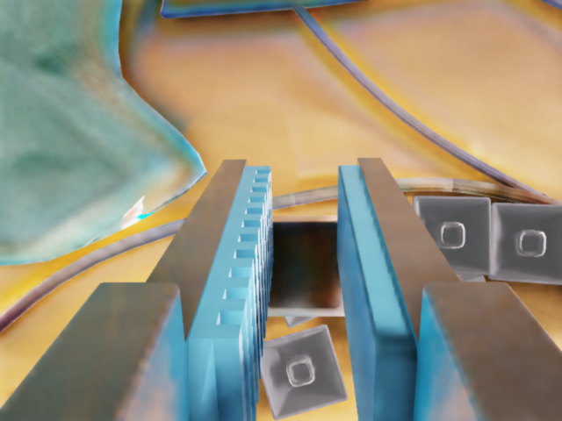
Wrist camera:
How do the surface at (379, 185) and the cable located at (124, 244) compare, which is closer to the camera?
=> the surface at (379, 185)
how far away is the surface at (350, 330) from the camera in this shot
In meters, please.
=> 0.065 m
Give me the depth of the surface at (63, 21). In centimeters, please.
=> 13.1 cm
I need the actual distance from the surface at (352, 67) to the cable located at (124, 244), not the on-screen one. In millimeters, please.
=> 72 mm
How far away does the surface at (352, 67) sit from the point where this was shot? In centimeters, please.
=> 14.2 cm
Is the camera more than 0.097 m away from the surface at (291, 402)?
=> yes
